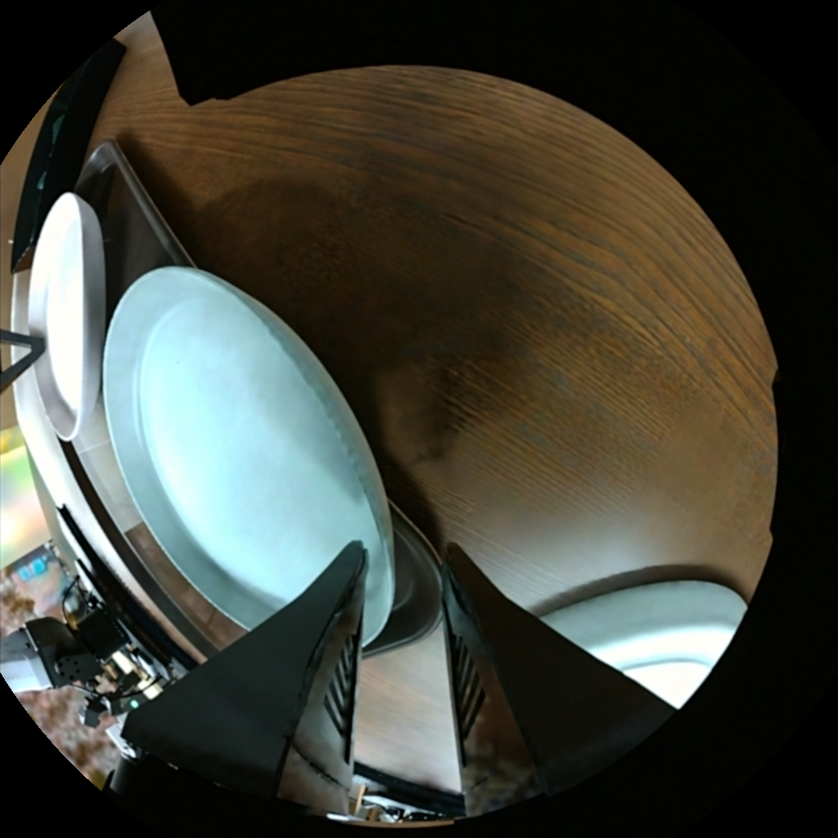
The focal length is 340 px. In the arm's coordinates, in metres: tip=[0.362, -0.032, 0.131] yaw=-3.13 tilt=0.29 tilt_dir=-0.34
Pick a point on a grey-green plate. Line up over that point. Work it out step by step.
Grey-green plate: at (232, 473)
Spot straight below the gripper: (429, 505)
Gap right in the picture ≈ -0.085 m
Gap up in the picture ≈ 0.005 m
Picture right, in the arm's axes = (cos(yaw), sin(yaw)) = (cos(-3.13), sin(-3.13)) = (-1.000, -0.012)
Picture up, in the arm's axes = (-sin(yaw), cos(yaw)) = (0.012, -1.000)
Move = gap right · picture right + gap up · picture up = -0.085 · (-1.000, -0.012) + 0.005 · (0.012, -1.000) = (0.085, -0.004) m
New position = tip + move = (0.362, -0.032) + (0.085, -0.004) = (0.447, -0.036) m
Length of the move = √(0.085² + (-0.004)²) = 0.085 m
Lined up before the move (within 0.02 m)? 0.085 ≥ 0.02, so no
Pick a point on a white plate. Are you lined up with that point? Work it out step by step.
White plate: at (56, 318)
Spot straight below the gripper: (429, 505)
Gap right in the picture ≈ -0.322 m
Gap up in the picture ≈ 0.096 m
Picture right, in the arm's axes = (cos(yaw), sin(yaw)) = (cos(-3.13), sin(-3.13)) = (-1.000, -0.012)
Picture up, in the arm's axes = (-sin(yaw), cos(yaw)) = (0.012, -1.000)
Move = gap right · picture right + gap up · picture up = -0.322 · (-1.000, -0.012) + 0.096 · (0.012, -1.000) = (0.323, -0.092) m
New position = tip + move = (0.362, -0.032) + (0.323, -0.092) = (0.685, -0.124) m
Length of the move = √(0.323² + (-0.092)²) = 0.336 m
Lined up (within 0.02 m)? 0.336 ≥ 0.02, so no
